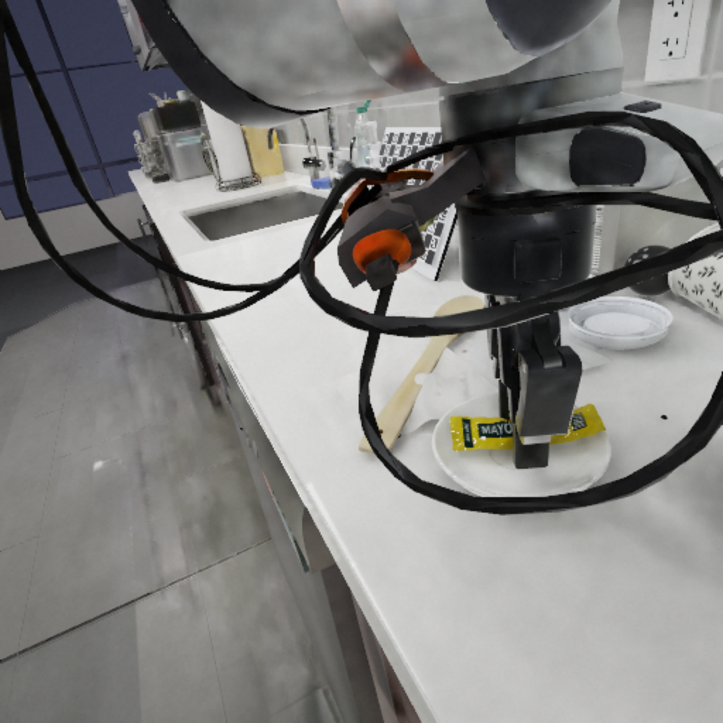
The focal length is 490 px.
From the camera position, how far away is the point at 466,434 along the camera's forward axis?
361 millimetres

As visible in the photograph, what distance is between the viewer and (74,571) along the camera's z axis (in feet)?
4.78

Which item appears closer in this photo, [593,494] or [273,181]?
[593,494]

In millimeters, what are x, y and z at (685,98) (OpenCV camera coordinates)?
(402, -327, 603)

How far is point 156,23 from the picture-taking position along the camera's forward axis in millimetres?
192

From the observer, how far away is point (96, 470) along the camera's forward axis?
1.88 meters

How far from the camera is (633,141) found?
19.4 cm

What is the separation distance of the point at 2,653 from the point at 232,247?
120.5 cm

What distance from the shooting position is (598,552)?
28.0 centimetres

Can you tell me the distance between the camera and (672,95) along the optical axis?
61.6 cm

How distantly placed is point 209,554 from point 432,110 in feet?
4.34

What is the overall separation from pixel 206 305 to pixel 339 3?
645mm

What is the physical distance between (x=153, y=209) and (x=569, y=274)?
1.78 metres

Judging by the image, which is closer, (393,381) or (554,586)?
(554,586)

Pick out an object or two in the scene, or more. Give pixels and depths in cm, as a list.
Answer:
- wooden spoon (429,359): 48.2 cm
- yellow sachet (470,434): 35.9 cm

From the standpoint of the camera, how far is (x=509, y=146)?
22.6cm

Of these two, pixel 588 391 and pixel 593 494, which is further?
pixel 588 391

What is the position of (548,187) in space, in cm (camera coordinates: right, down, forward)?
(8.6, -8.0, 22.4)
